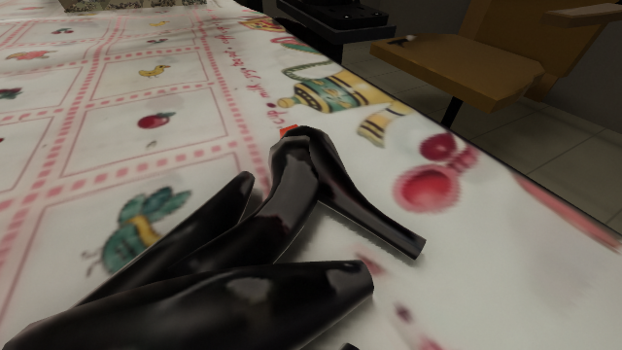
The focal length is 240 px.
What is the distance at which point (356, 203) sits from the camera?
7.5 cm

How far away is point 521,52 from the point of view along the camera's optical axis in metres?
1.070

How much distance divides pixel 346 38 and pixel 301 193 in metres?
0.250

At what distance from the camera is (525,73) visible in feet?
3.041

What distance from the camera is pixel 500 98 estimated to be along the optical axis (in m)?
0.782

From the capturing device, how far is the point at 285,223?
65mm

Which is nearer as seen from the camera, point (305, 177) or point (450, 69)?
point (305, 177)

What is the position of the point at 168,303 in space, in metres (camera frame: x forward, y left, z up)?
(0.044, 0.026, -0.024)

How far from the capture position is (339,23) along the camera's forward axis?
0.841ft

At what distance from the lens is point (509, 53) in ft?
3.563

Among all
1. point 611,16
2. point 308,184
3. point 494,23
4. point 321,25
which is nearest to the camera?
point 308,184

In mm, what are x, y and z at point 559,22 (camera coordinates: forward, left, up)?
(582, -607, 372)

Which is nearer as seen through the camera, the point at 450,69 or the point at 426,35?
the point at 450,69

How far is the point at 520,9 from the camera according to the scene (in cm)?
103.2

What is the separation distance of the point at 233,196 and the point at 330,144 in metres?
0.038

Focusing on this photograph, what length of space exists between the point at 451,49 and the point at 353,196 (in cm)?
136.9

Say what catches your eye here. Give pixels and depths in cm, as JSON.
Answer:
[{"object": "chair", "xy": [473, 69], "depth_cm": 94.7}]

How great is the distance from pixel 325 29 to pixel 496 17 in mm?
1337
